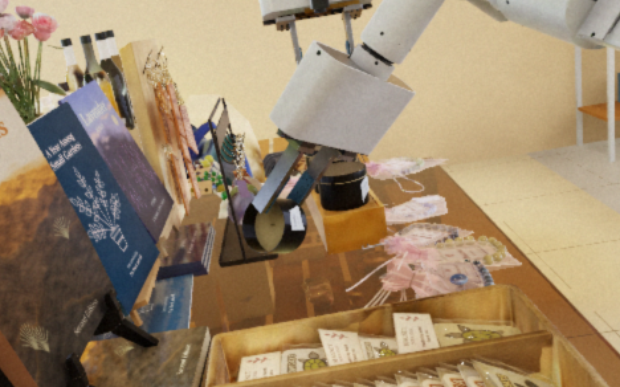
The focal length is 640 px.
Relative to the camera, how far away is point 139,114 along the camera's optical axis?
916 mm

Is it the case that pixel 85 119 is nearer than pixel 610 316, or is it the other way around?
pixel 85 119

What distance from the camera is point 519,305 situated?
55.4 centimetres

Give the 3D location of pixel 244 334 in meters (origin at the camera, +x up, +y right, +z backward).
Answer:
(-0.125, -0.058, -0.564)

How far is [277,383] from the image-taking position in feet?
1.599

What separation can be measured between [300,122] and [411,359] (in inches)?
10.02

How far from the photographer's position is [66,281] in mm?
537

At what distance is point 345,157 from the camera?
0.721m

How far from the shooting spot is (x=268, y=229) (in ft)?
2.431

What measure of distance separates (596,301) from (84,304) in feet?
6.707

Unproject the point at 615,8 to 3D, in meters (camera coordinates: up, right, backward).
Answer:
(0.129, 0.213, -0.462)

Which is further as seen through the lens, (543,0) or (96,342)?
(96,342)

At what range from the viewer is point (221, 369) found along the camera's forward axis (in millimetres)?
541

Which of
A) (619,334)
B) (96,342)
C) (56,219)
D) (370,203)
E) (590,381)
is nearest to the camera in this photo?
(590,381)

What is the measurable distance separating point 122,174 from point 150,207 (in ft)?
0.201

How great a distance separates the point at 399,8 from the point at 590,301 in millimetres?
1887

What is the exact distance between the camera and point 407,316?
563mm
